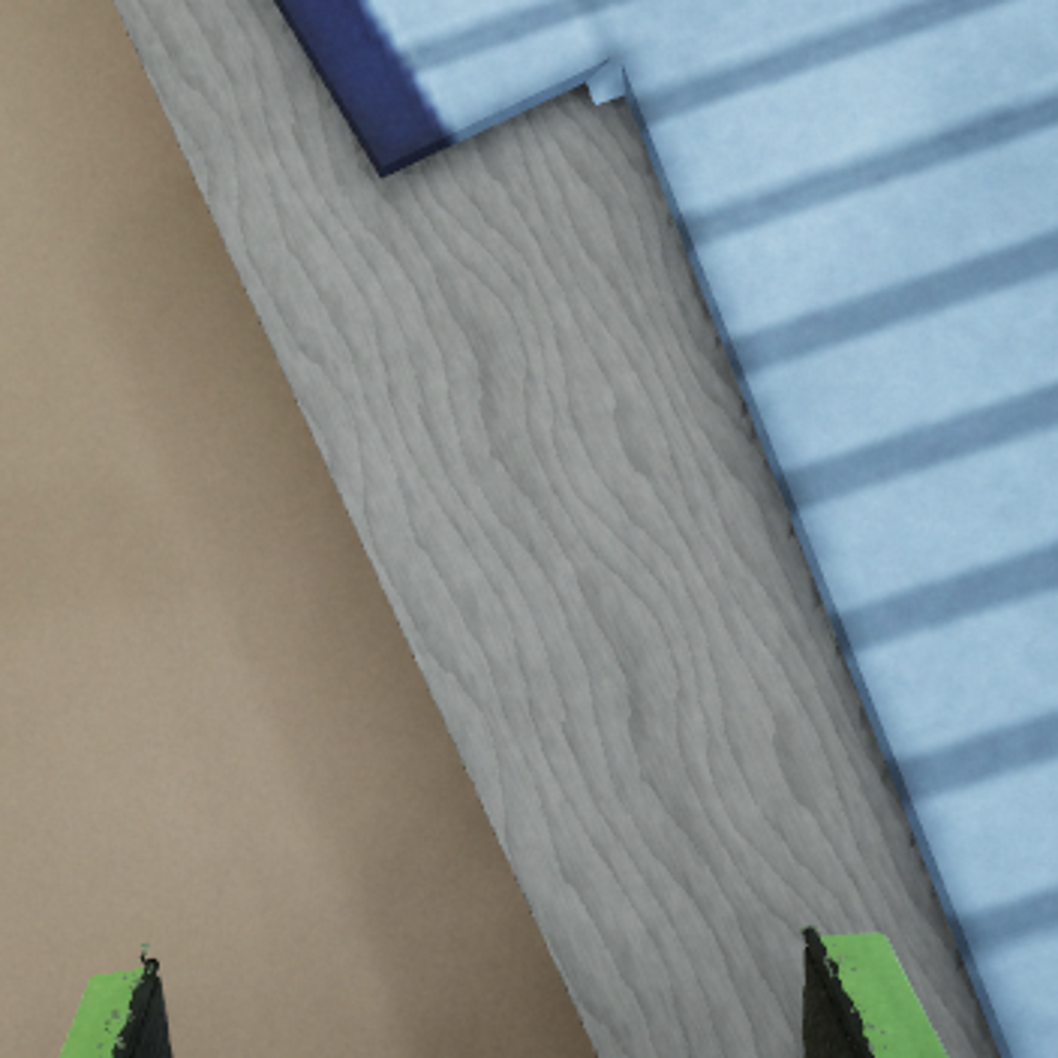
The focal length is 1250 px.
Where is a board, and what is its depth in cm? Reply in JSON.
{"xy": [629, 752], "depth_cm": 21.9}
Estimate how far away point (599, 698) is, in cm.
22.1
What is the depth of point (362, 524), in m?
0.232
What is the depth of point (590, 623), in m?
0.224
